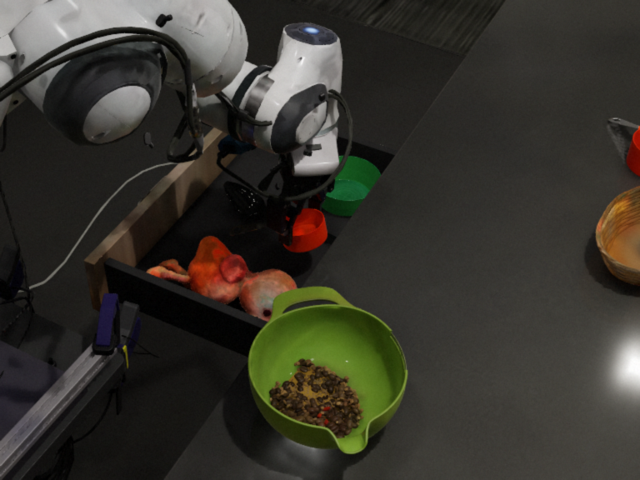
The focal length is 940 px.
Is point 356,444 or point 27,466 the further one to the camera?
point 27,466

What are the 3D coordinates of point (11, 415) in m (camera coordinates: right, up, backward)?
(-0.400, -0.227, -1.223)

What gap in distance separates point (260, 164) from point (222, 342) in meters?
0.420

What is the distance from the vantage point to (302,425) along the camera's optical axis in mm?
1037

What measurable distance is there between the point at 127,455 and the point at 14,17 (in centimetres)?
152.0

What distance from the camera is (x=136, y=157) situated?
2.943m

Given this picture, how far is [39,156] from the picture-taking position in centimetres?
292.8

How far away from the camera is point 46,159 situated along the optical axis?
291.7cm

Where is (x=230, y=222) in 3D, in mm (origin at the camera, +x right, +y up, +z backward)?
(-151, 30, -1590)

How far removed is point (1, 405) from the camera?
1.233 metres

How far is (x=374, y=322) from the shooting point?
1.157m

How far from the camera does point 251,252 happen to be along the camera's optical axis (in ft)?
5.048

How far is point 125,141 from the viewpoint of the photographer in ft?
9.836

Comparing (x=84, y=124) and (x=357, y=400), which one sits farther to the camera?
(x=357, y=400)

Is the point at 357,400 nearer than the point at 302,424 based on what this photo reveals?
No

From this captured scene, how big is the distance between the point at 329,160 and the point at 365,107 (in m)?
1.944

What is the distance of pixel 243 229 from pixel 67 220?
139.6cm
